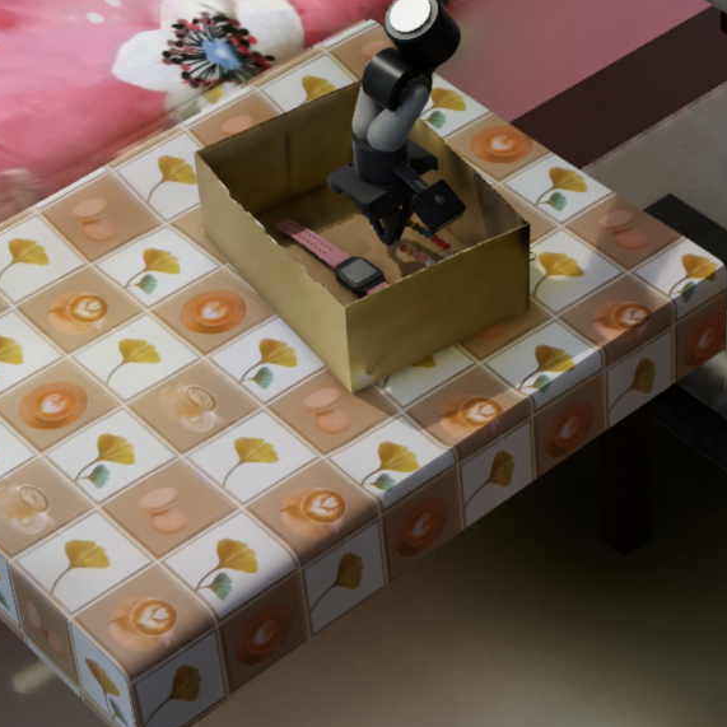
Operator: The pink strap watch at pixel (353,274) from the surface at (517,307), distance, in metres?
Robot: 0.2 m
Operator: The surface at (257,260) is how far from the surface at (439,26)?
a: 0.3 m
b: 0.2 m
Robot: a
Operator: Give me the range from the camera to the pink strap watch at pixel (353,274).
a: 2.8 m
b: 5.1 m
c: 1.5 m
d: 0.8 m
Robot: a
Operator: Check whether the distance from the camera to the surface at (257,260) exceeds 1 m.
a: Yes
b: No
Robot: a
